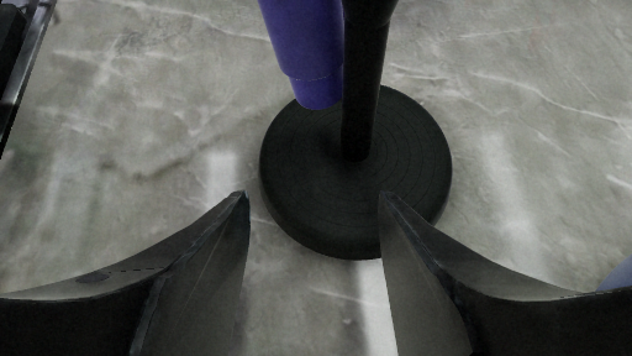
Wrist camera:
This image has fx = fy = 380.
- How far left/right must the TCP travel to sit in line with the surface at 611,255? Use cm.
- right: 15.9 cm
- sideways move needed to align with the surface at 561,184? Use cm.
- right: 14.3 cm
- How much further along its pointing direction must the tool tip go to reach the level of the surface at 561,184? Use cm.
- 4.8 cm
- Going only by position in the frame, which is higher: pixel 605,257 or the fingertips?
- the fingertips
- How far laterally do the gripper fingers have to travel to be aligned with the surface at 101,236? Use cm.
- left: 11.9 cm
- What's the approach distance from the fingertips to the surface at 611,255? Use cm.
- 0.7 cm
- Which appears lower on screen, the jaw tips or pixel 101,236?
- pixel 101,236
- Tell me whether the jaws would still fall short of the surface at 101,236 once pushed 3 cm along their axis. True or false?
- false
